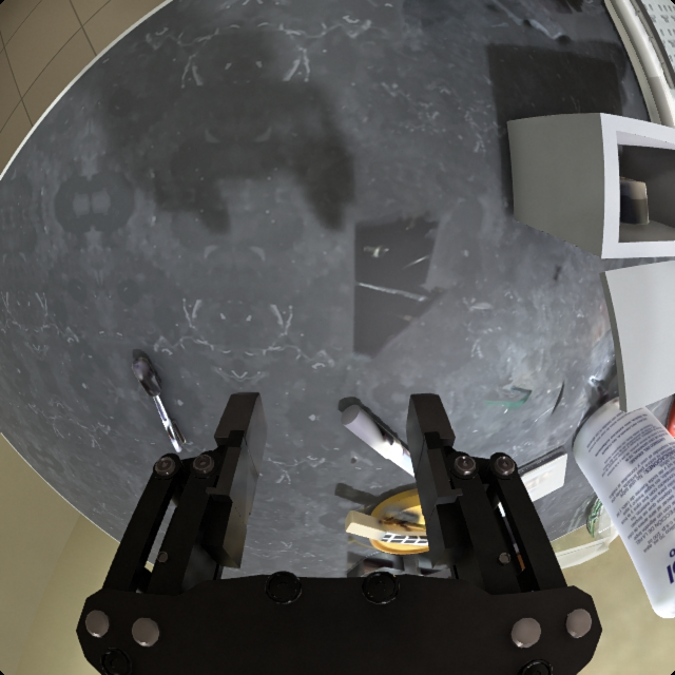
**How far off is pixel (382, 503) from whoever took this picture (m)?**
0.260 m from the camera.

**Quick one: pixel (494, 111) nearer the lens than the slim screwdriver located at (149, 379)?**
yep

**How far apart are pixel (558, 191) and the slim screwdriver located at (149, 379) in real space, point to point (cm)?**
Roughly 24.4 cm in a straight line.

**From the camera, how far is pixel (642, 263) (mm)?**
Somewhere near 155 mm.

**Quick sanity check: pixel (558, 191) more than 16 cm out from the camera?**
nope

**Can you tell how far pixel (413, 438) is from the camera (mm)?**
Around 87 mm.

